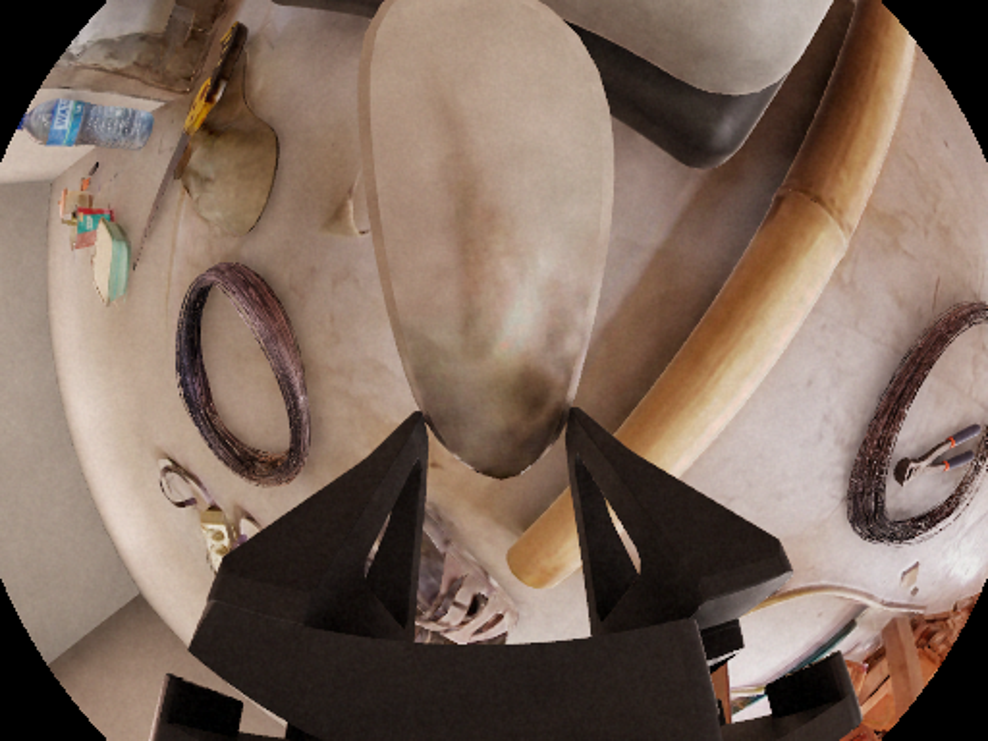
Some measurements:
1. Estimate how much forward motion is left before the fingertips come level with the crumpled brown cloth located at (232,190). Roughly is fine.
29 cm
2. Q: how far are the fingertips from the bamboo stick located at (815,201)? Roughly is fine.
25 cm
3. How far to the side of the end effector does the crumpled brown cloth located at (232,190) lie? Roughly is fine.
29 cm to the left
